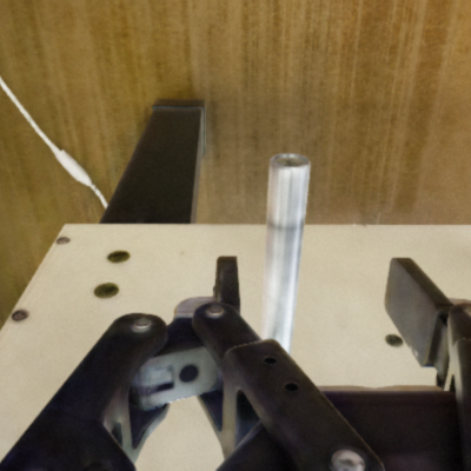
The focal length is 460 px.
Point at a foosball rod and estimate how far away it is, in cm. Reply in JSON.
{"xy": [292, 196], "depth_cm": 17.5}
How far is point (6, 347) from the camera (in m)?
0.332
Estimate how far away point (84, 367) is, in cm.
9.7
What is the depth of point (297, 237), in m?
0.186
